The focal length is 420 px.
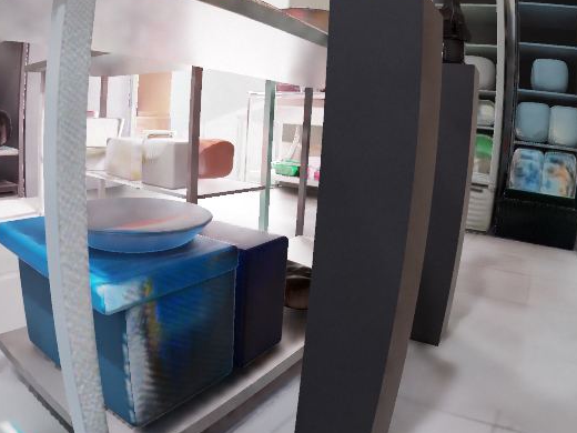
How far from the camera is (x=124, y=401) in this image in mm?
612

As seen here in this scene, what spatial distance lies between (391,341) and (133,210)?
517 mm

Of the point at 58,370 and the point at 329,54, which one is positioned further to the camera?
the point at 58,370

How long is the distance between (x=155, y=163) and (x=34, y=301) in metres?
0.88

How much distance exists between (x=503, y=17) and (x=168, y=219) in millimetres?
2509

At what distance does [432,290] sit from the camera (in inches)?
45.32

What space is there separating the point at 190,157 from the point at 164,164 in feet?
0.54

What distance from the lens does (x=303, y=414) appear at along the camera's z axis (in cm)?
69.7

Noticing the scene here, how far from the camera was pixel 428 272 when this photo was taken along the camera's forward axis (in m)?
1.15

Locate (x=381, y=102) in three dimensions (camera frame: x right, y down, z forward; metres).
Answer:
(0.125, -0.151, 0.545)

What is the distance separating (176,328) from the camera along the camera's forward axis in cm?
66.4

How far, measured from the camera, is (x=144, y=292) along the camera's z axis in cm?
59.0

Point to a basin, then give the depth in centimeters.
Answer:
[108,214], 72.0 centimeters

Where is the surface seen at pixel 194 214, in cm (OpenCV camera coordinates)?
(-17.5, -0.2, 77.9)

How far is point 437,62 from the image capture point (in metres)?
0.59

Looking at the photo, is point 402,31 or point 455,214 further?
point 455,214

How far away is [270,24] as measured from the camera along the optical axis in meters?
0.66

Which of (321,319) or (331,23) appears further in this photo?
(321,319)
